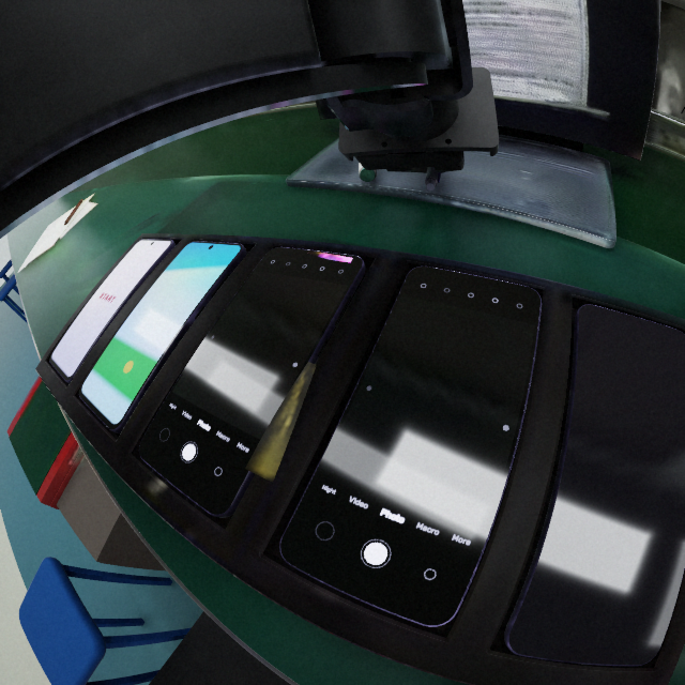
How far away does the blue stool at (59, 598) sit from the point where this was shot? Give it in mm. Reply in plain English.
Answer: From where the picture was taken, the blue stool at (59, 598) is about 362 mm away.
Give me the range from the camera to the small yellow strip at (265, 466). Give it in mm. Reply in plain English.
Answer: By my estimate, the small yellow strip at (265, 466) is 139 mm from the camera.
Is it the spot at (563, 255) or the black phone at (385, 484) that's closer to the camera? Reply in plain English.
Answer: Of the spot at (563, 255) and the black phone at (385, 484), nearest the camera position is the black phone at (385, 484).
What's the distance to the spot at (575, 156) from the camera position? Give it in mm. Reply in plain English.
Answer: By my estimate, the spot at (575, 156) is 254 mm from the camera.
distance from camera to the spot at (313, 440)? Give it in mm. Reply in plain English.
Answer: The spot at (313, 440) has a depth from the camera of 143 mm.
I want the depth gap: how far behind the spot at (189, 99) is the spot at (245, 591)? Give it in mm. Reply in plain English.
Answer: Behind the spot at (189, 99), at a greater camera distance, sits the spot at (245, 591), by 77 mm.
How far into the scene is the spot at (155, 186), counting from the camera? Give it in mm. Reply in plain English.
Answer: Along the camera's viewing axis, the spot at (155, 186) is 490 mm out.
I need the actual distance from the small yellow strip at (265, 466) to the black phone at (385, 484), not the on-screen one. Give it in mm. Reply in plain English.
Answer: Taking depth into account, the small yellow strip at (265, 466) and the black phone at (385, 484) are 53 mm apart.
